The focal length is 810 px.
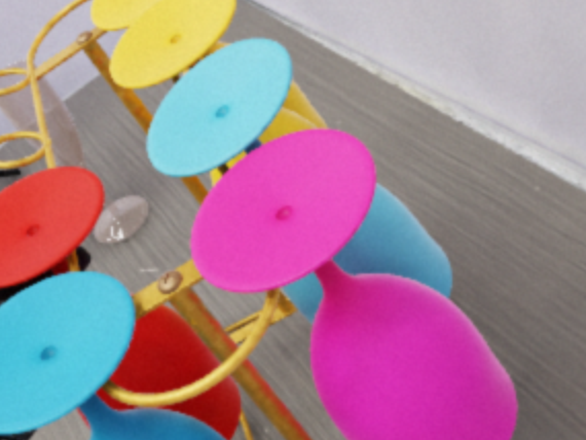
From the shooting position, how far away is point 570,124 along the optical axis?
717 mm

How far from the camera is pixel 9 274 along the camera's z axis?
1.112ft

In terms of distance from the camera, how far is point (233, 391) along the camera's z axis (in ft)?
1.499

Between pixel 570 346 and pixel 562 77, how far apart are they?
8.79 inches

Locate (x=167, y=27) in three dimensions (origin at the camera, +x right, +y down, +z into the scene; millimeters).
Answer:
(-66, -100, 427)

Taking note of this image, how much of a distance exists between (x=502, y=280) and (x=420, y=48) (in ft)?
0.974

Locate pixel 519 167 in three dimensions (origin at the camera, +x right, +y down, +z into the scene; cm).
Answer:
(20.0, -4.6, 74.0)

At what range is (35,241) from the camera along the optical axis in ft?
1.167

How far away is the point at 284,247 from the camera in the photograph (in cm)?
28.6

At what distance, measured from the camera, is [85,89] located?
115.7cm

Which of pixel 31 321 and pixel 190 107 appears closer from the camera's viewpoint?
pixel 31 321

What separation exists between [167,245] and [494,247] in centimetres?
34.3

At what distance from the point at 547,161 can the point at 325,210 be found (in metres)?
0.542

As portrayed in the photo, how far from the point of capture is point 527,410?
0.581m

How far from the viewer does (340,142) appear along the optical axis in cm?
30.5
